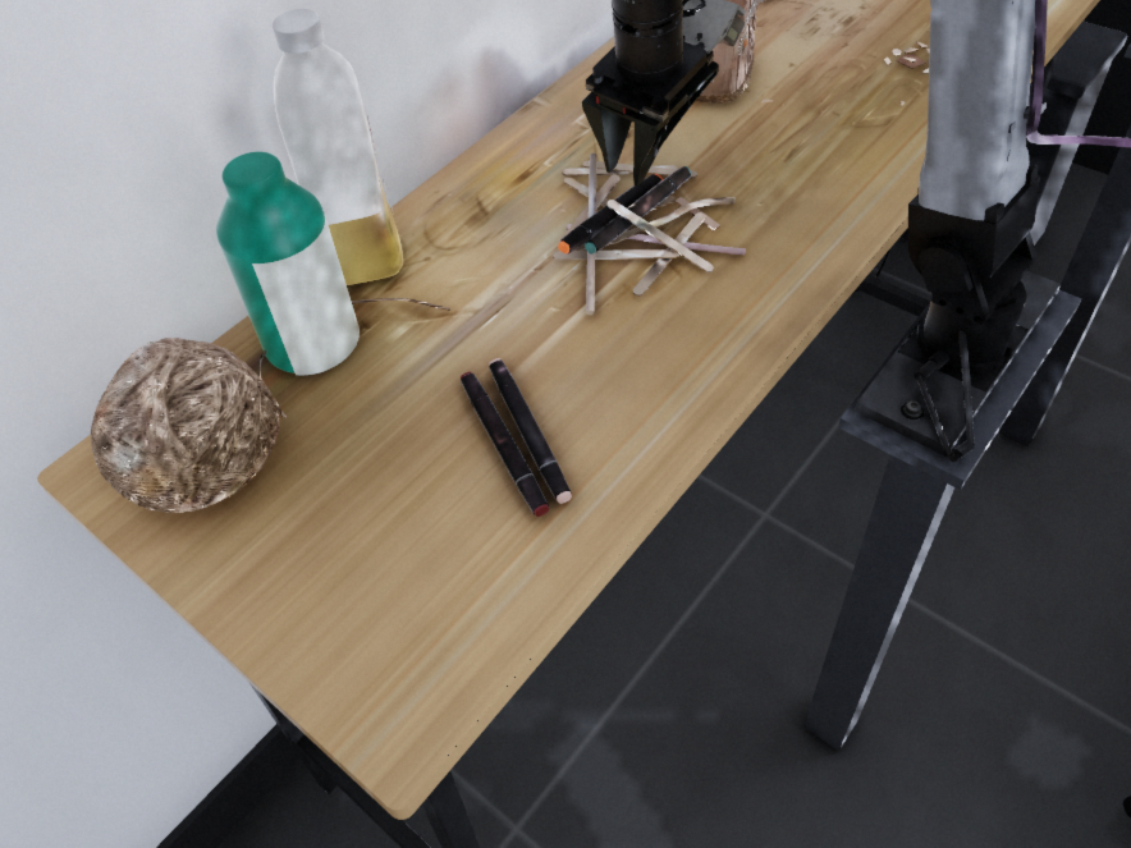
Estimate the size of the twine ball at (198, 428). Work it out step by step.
Actual span: about 12.6 cm
Edges: (94, 412), (275, 441)
Span in pixels = sqrt((275 - 94)^2 + (441 - 412)^2) = 183 px
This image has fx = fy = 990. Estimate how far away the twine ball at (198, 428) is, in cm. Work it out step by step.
Distance from the camera = focal length * actual span / span in pixels = 990 * 12.6 / 183 = 68.2 cm
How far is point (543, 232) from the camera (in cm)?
93.5
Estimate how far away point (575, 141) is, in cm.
102.6
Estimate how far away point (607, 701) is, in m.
1.385
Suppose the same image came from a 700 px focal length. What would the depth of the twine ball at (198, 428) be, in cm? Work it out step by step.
Distance from the camera = focal length * actual span / span in pixels = 700 * 12.6 / 183 = 48.2 cm
